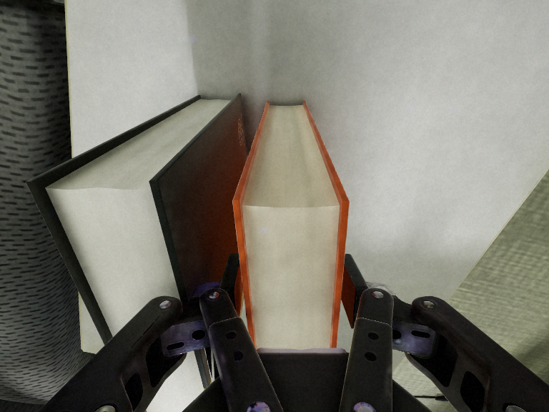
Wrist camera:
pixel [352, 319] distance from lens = 5.3 inches
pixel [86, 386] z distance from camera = 3.2 inches
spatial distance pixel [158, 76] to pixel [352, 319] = 11.9 inches
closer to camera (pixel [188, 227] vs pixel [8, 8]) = pixel [188, 227]
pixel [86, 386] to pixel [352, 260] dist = 4.7 inches
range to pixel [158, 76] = 12.2 inches
